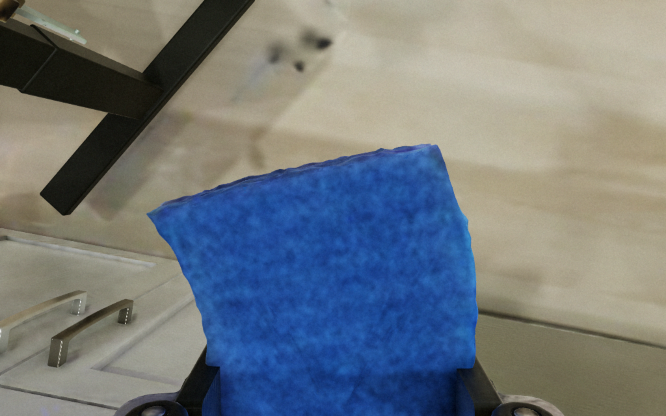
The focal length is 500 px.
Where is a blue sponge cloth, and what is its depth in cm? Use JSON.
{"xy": [379, 233], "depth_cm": 11.3}
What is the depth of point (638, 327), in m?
1.083
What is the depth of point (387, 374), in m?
0.114
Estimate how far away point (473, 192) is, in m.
1.081
